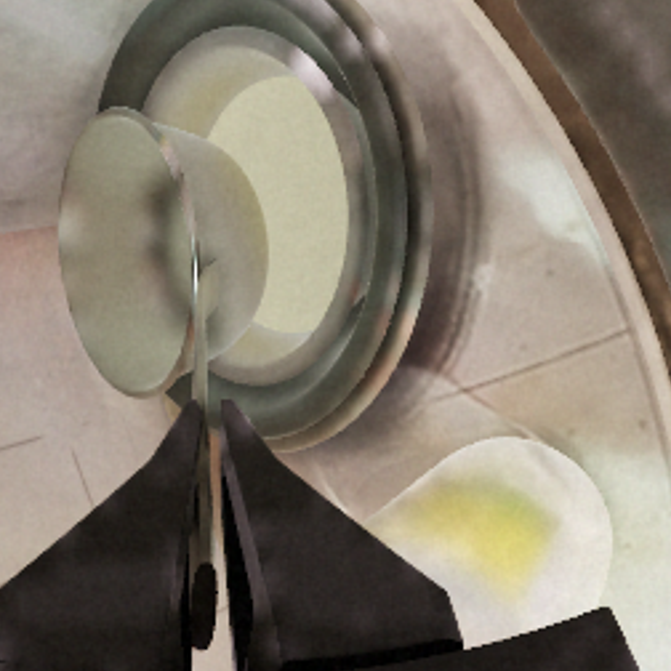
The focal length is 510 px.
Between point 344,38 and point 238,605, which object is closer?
point 238,605

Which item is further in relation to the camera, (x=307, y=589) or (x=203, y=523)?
(x=203, y=523)

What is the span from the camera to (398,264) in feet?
0.762

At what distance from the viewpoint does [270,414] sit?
0.319 metres

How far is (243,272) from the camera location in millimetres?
273

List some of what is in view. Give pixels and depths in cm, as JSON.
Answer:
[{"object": "silver long handled ladle", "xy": [187, 294], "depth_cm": 37.7}]

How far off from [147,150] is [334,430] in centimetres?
23.2

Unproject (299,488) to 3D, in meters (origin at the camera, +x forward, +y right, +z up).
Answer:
(0.072, -0.005, -0.022)

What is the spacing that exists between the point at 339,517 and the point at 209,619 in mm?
28

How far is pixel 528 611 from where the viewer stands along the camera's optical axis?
0.196m

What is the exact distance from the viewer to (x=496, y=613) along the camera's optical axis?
0.187 meters

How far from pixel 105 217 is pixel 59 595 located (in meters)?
0.370

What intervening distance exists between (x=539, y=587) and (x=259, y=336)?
10.99 inches

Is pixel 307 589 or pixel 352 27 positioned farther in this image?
pixel 352 27

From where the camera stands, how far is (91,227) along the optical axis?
0.353 m

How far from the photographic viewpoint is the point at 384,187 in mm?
224

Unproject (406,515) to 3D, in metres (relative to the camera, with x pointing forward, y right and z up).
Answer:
(0.255, 0.040, -0.093)

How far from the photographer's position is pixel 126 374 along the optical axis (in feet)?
1.072
